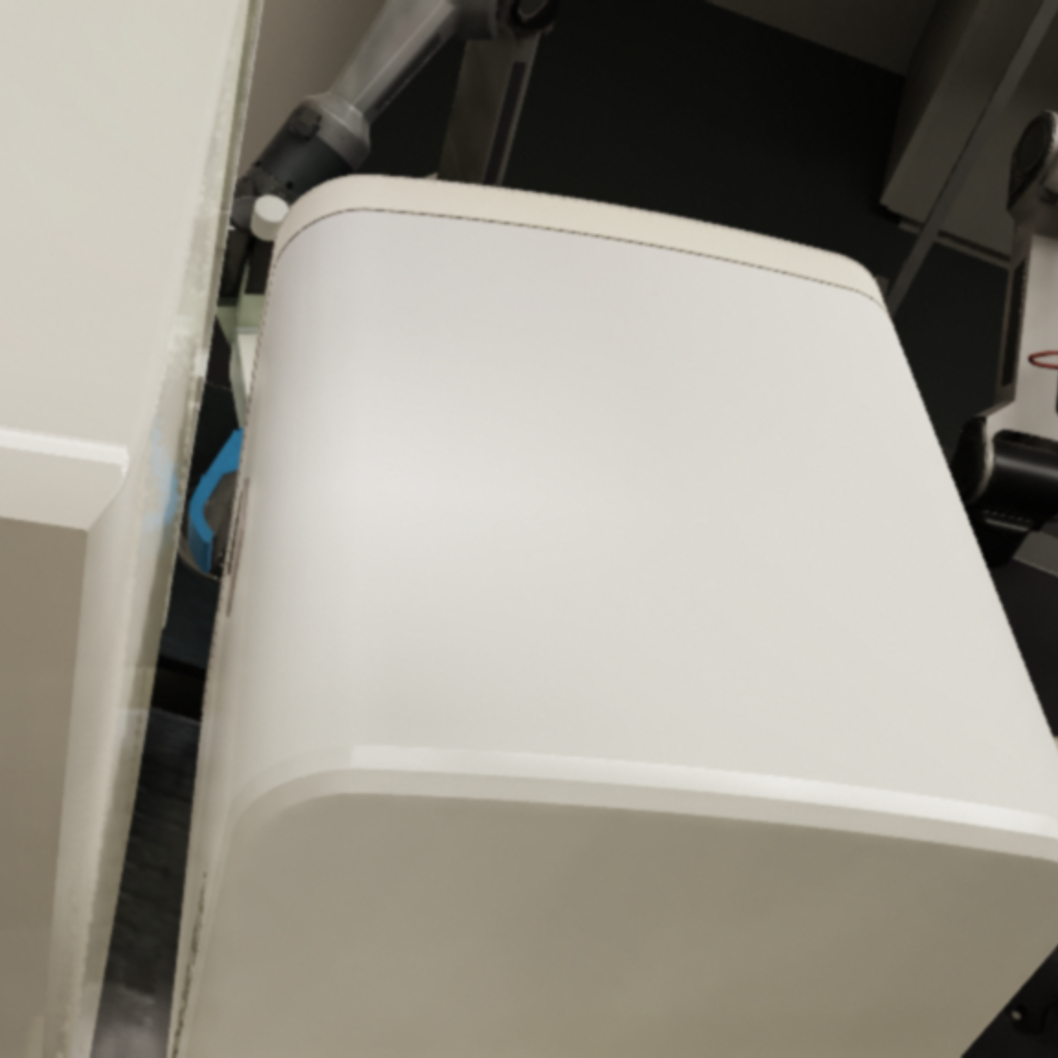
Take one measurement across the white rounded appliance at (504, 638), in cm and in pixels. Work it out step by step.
Actual size ≈ 25.8 cm
Edge pixels: (217, 610), (1035, 692)
Size in pixels = √((1035 - 217)² + (692 - 610)²) = 822 px
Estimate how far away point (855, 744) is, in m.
0.446
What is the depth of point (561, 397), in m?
0.531
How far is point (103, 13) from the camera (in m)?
0.450
